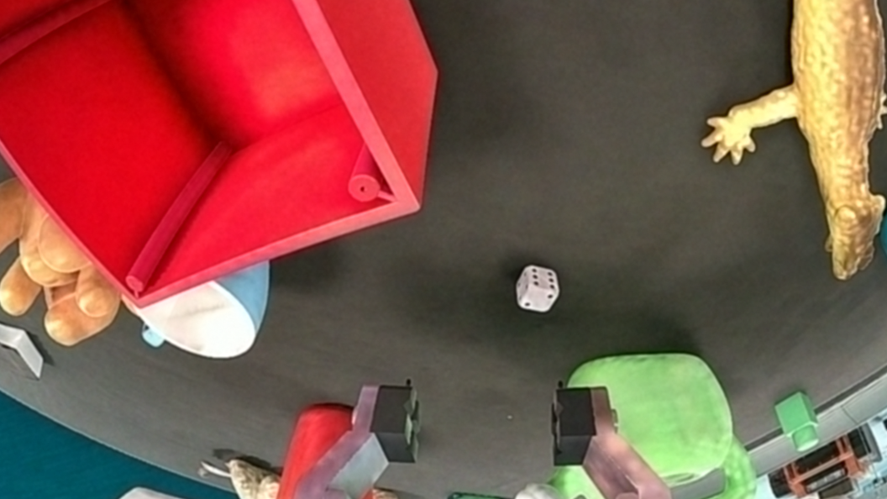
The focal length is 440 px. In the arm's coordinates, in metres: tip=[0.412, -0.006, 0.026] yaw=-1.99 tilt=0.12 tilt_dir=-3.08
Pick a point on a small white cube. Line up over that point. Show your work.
Small white cube: at (537, 285)
Where the gripper would land: (478, 204)
Gap right in the picture ≈ 0.026 m
Gap up in the picture ≈ -0.038 m
Picture right, in the arm's axes = (cos(yaw), sin(yaw)) = (cos(-1.99), sin(-1.99)) = (-0.407, -0.913)
Picture up, in the arm's axes = (-sin(yaw), cos(yaw)) = (0.913, -0.407)
Move = gap right × picture right + gap up × picture up = 0.026 × (-0.407, -0.913) + (-0.038) × (0.913, -0.407) = (-0.045, -0.008) m
Goal = tip + move = (0.412, -0.006) + (-0.045, -0.008) = (0.367, -0.014) m
Distance to move = √((-0.045)² + (-0.008)²) = 0.046 m
Lined up before the move (within 0.02 m)? 0.046 ≥ 0.02, so no
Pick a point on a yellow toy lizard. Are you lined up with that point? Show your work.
Yellow toy lizard: at (842, 16)
Where the gripper would land: (478, 204)
Gap right in the picture ≈ 0.120 m
Gap up in the picture ≈ 0.104 m
Picture right, in the arm's axes = (cos(yaw), sin(yaw)) = (cos(-1.99), sin(-1.99)) = (-0.407, -0.913)
Picture up, in the arm's axes = (-sin(yaw), cos(yaw)) = (0.913, -0.407)
Move = gap right × picture right + gap up × picture up = 0.120 × (-0.407, -0.913) + 0.104 × (0.913, -0.407) = (0.046, -0.152) m
Goal = tip + move = (0.412, -0.006) + (0.046, -0.152) = (0.458, -0.158) m
Distance to move = √(0.046² + (-0.152)²) = 0.159 m
Lined up (within 0.02 m)? 0.159 ≥ 0.02, so no
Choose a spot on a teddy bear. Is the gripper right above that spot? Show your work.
Teddy bear: at (254, 497)
Where the gripper would land: (478, 204)
Gap right in the picture ≈ -0.266 m
Gap up in the picture ≈ -0.329 m
Picture right, in the arm's axes = (cos(yaw), sin(yaw)) = (cos(-1.99), sin(-1.99)) = (-0.407, -0.913)
Picture up, in the arm's axes = (-sin(yaw), cos(yaw)) = (0.913, -0.407)
Move = gap right × picture right + gap up × picture up = -0.266 × (-0.407, -0.913) + (-0.329) × (0.913, -0.407) = (-0.192, 0.377) m
Goal = tip + move = (0.412, -0.006) + (-0.192, 0.377) = (0.220, 0.371) m
Distance to move = √((-0.192)² + 0.377²) = 0.423 m
Lined up (within 0.02 m)? 0.423 ≥ 0.02, so no
